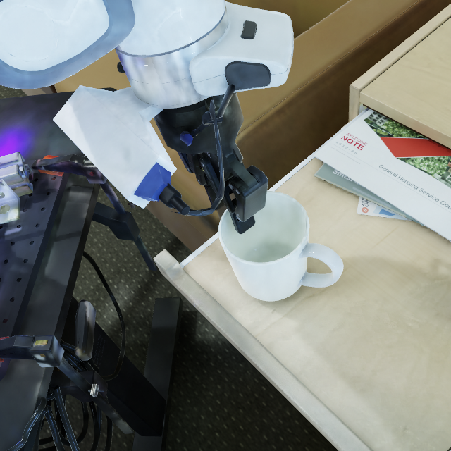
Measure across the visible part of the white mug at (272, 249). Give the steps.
Real size ≈ 8.8 cm
Edge pixels: (232, 269), (309, 232)
Size in pixels = sqrt((309 - 232)^2 + (269 - 232)^2) = 85 px
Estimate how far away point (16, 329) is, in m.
0.542
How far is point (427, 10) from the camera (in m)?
0.871
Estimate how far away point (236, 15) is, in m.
0.373
